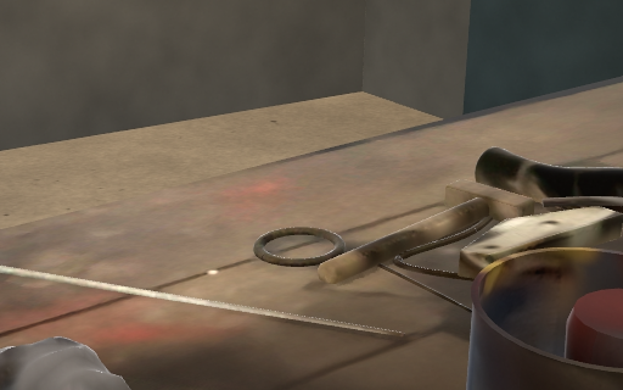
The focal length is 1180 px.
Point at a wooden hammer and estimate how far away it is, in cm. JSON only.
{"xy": [473, 202], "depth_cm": 82.9}
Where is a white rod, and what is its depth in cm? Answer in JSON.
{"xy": [114, 288], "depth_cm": 71.8}
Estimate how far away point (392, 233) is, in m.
0.776
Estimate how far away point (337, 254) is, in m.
0.768
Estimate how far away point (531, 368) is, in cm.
39.4
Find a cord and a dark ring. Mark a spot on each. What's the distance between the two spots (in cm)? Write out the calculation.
Cord: pixel (442, 241), depth ~ 78.8 cm
Dark ring: pixel (335, 252), depth ~ 76.7 cm
Difference in the image plane ~ 7.2 cm
Depth difference = 78.8 - 76.7 = 2.1 cm
Total distance = sqrt(difference in the image plane**2 + depth difference**2) = sqrt(7.2**2 + 2.1**2) = 7.5 cm
